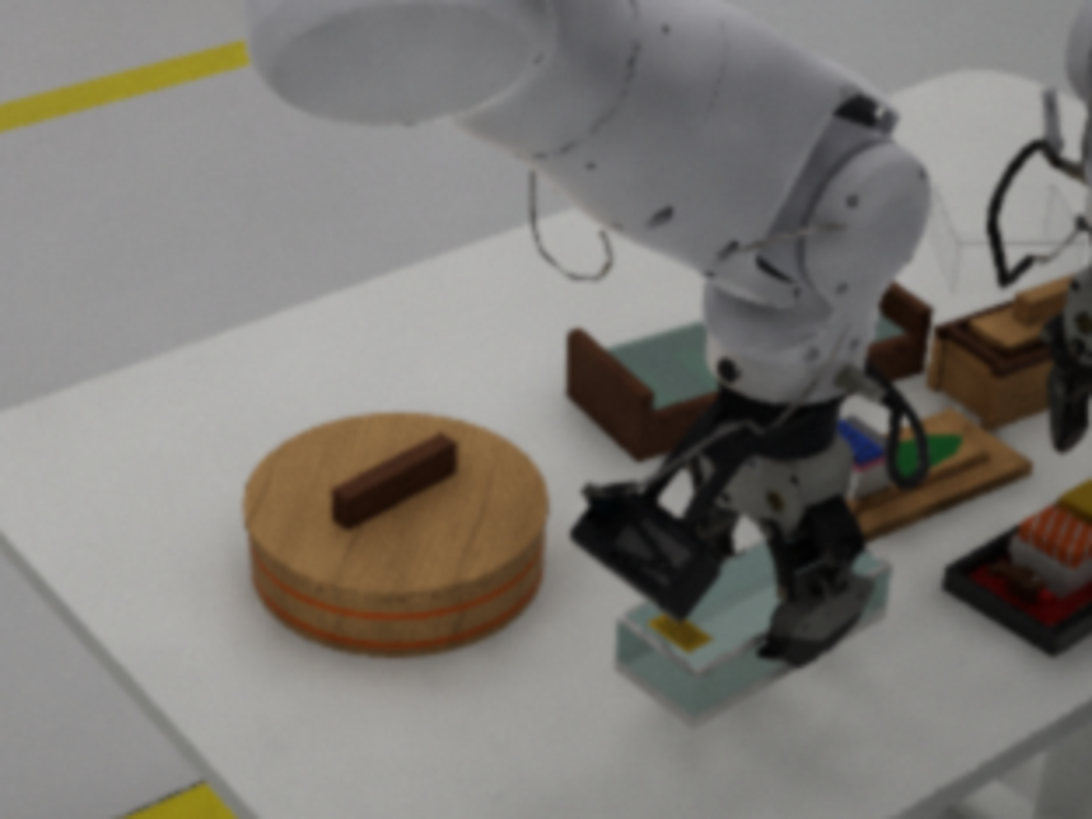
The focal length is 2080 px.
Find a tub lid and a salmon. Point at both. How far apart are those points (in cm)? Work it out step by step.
Tub lid: pixel (421, 509), depth ≈ 118.6 cm
Salmon: pixel (1037, 530), depth ≈ 116.5 cm
Difference in the image plane ≈ 34.5 cm
Depth difference = 118.6 - 116.5 = 2.1 cm
Distance = √(difference in the image plane² + depth difference²) = √(34.5² + 2.1²) = 34.6 cm
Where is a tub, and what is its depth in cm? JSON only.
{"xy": [491, 614], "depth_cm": 115.3}
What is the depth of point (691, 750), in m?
1.08
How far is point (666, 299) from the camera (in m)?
1.48
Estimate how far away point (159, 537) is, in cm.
124.5
